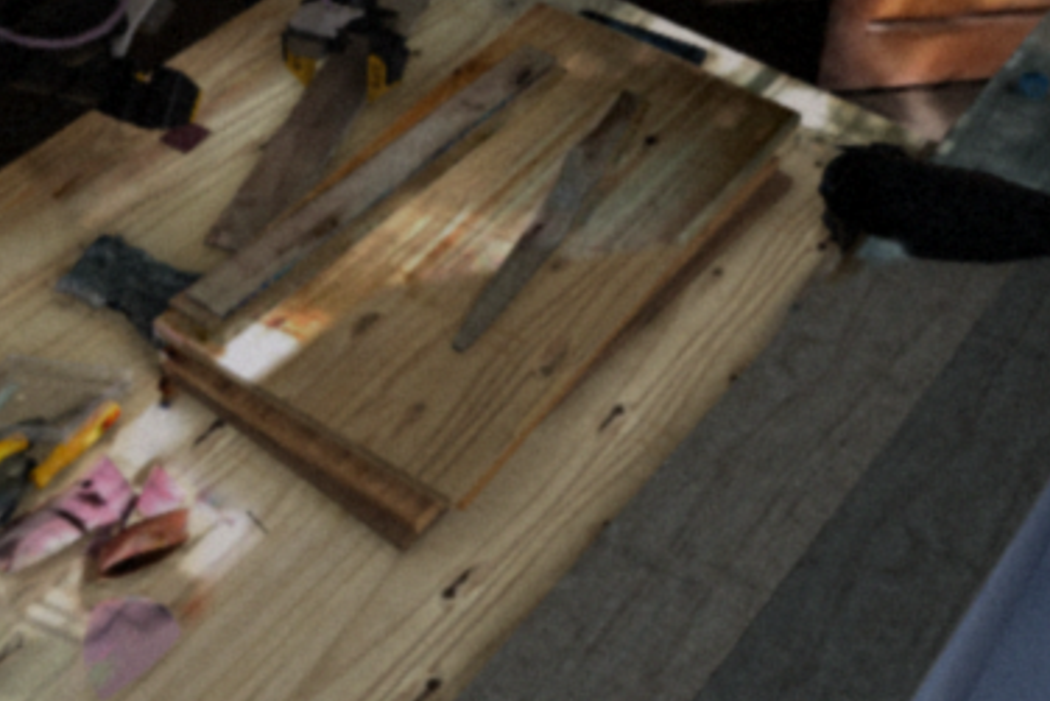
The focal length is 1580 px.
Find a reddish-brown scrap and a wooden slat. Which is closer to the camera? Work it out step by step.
Reddish-brown scrap: at (143, 537), depth ≈ 127.5 cm
Wooden slat: at (308, 227), depth ≈ 146.0 cm
Compare the depths: 127.5 < 146.0
Closer to the camera: reddish-brown scrap
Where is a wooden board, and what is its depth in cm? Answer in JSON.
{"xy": [691, 146], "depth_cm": 158.8}
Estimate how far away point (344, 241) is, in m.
1.47
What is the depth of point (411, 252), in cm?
146.1
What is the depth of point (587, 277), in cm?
144.8
